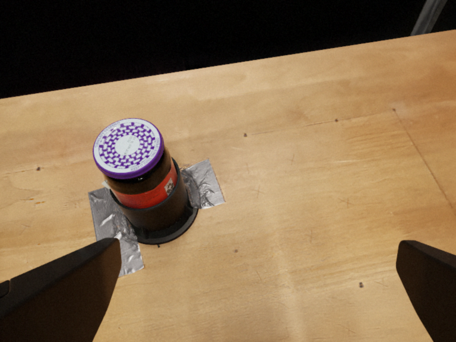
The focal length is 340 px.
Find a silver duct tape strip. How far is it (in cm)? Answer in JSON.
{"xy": [199, 196], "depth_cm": 44.2}
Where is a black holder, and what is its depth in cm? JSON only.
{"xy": [149, 228], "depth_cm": 40.2}
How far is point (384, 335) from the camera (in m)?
0.35
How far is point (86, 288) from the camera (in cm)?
8.6
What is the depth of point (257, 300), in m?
0.38
